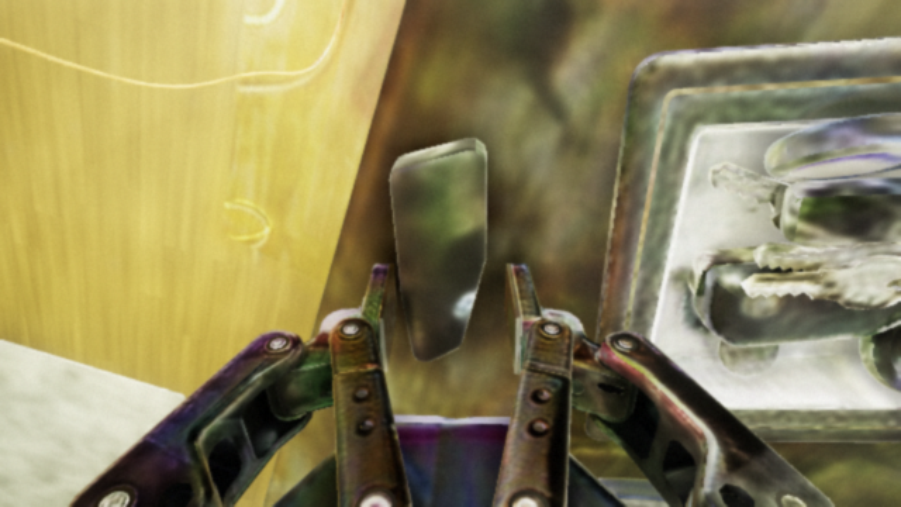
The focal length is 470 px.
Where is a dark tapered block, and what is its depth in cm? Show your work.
Pixel: (454, 176)
Edges: (397, 249), (485, 249)
Size in pixels = 485 - 397 = 88 px
Actual size ≈ 2.9 cm
Depth = focal length × actual size / size in pixels = 470 × 2.9 / 88 = 15.5 cm
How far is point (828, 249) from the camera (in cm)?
13.9
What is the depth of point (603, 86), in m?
0.140
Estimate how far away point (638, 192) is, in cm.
13.0
